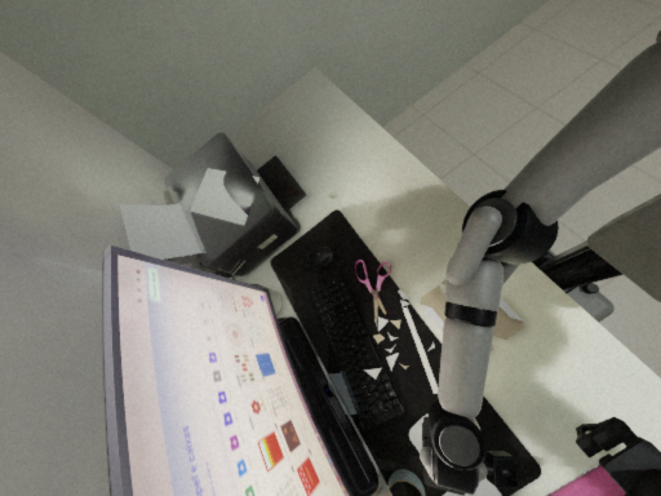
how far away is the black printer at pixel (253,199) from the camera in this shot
68.9 cm.
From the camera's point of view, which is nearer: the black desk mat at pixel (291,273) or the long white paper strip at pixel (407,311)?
The long white paper strip.
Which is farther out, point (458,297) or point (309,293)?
Point (309,293).
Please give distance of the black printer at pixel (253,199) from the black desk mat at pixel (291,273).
24.3 cm.
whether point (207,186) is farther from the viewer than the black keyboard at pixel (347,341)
Yep.
